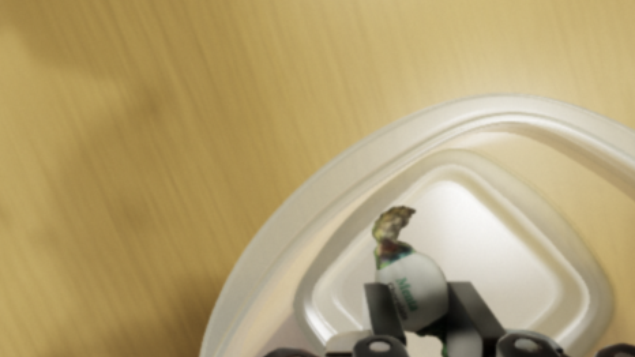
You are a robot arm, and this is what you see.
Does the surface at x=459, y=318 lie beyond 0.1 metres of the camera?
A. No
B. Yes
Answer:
B. Yes
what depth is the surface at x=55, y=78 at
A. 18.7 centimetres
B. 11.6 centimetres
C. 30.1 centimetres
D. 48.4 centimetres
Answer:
A. 18.7 centimetres
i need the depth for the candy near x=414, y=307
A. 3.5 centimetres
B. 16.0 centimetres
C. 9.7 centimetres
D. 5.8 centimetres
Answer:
B. 16.0 centimetres
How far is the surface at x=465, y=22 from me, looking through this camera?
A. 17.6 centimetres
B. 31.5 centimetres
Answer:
A. 17.6 centimetres
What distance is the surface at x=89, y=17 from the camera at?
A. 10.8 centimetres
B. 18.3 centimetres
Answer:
B. 18.3 centimetres
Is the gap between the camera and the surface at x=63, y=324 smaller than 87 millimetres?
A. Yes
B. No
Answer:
B. No
